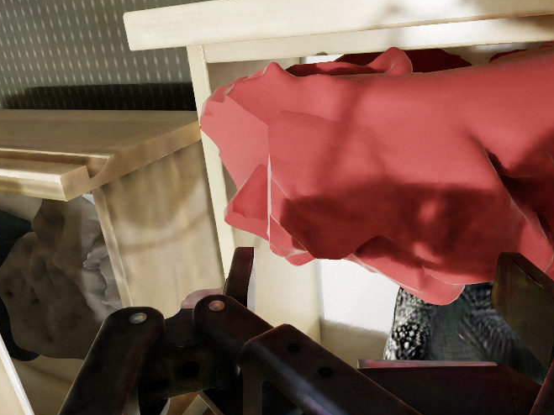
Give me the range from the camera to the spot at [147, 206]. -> 381 mm
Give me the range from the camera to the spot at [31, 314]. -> 636 mm
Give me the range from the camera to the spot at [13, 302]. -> 650 mm
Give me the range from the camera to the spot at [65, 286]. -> 520 mm
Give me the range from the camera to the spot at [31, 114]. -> 542 mm
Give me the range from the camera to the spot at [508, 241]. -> 170 mm
